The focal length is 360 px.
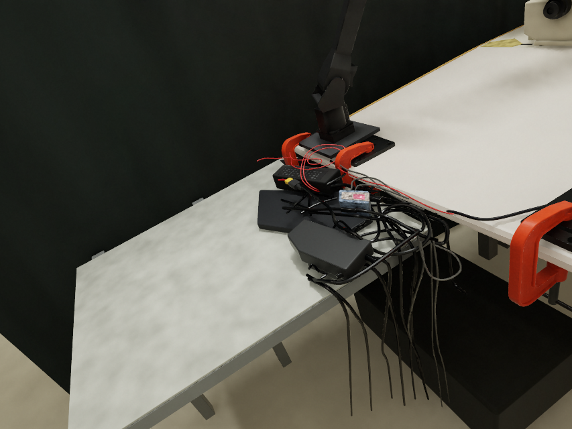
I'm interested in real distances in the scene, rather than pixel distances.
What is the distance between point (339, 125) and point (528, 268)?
0.489 metres

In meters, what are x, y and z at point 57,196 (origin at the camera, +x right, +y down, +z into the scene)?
(-0.555, -0.045, 0.852)

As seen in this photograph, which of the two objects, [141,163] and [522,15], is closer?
[141,163]

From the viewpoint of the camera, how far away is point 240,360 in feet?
1.705

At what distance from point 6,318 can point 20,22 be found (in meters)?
0.724

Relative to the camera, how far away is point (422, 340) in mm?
957

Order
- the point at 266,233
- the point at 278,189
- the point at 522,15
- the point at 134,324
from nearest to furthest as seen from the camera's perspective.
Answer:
1. the point at 134,324
2. the point at 266,233
3. the point at 278,189
4. the point at 522,15

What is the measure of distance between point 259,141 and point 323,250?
0.572 m

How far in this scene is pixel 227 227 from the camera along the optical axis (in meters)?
0.793

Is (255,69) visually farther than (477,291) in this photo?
No

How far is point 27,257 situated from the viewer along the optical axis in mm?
872

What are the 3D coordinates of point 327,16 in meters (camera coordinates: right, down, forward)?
(0.110, -0.528, 0.966)

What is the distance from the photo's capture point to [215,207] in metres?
0.886

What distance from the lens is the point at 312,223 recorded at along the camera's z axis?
0.636 metres

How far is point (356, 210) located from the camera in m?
0.611

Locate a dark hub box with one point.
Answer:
(310, 235)

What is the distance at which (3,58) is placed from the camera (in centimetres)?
71.1

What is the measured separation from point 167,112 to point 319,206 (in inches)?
18.89
